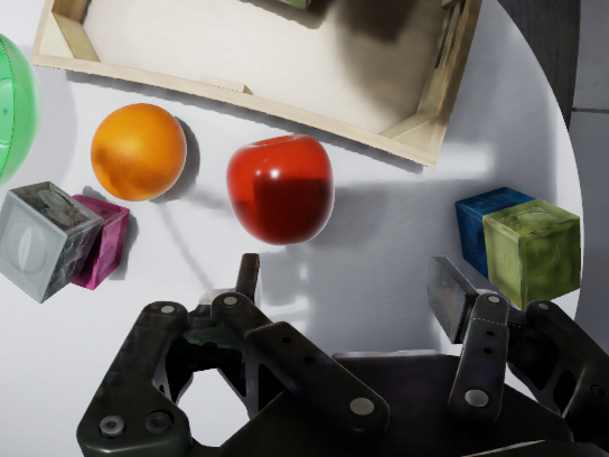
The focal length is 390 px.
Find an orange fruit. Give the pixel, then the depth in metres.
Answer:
(150, 140), 0.230 metres

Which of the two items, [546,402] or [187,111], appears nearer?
[546,402]

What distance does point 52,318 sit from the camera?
0.33m

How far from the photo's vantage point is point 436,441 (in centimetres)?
6.9

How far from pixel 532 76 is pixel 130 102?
13.57 inches

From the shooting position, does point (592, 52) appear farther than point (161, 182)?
Yes

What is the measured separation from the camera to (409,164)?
1.015ft

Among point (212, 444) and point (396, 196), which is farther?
point (212, 444)

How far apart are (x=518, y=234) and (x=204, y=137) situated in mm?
239

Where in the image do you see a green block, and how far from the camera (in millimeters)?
(551, 236), 222 millimeters

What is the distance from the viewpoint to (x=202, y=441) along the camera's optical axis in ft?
1.25

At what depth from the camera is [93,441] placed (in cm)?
5.9

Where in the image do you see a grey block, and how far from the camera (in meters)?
[40,255], 0.203 meters

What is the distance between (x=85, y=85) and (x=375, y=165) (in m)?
0.25

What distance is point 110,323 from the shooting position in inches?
13.18

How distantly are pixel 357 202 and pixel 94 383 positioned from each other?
330 mm

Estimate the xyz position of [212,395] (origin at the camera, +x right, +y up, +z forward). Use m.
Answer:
(-0.092, -0.170, 0.363)

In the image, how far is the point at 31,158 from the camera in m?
0.29

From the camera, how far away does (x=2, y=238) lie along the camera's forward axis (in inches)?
7.89

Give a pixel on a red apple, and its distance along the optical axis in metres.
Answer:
(291, 184), 0.235 metres

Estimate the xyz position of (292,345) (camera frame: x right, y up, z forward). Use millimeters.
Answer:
(-3, -27, 89)
